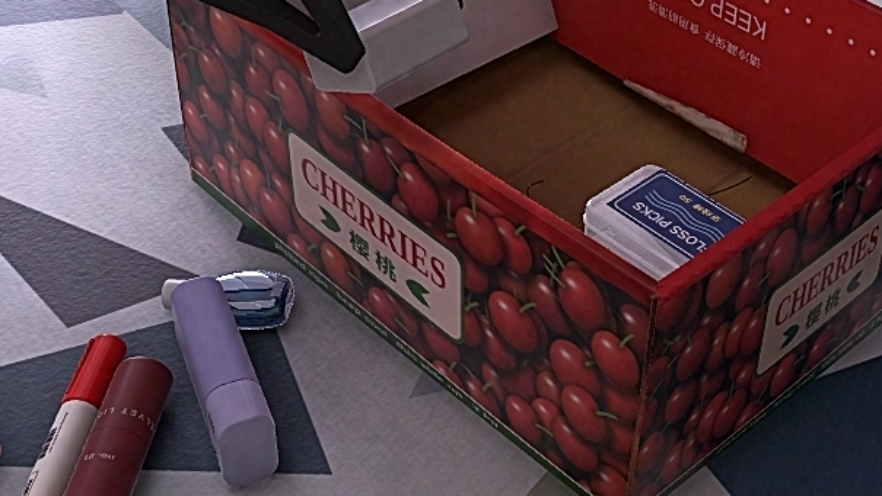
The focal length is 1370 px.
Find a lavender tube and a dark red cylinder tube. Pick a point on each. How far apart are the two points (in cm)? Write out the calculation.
Lavender tube: pixel (233, 447), depth ≈ 50.8 cm
Dark red cylinder tube: pixel (105, 495), depth ≈ 49.2 cm
Offset across the image ≈ 4.3 cm
Depth offset = 50.8 - 49.2 = 1.6 cm
Straight-line distance = sqrt(offset across the image^2 + depth offset^2) = sqrt(4.3^2 + 1.6^2) = 4.6 cm
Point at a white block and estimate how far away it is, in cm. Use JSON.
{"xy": [424, 29], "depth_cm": 46.5}
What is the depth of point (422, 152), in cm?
50.5
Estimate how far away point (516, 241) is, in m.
0.488
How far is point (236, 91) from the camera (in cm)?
59.3
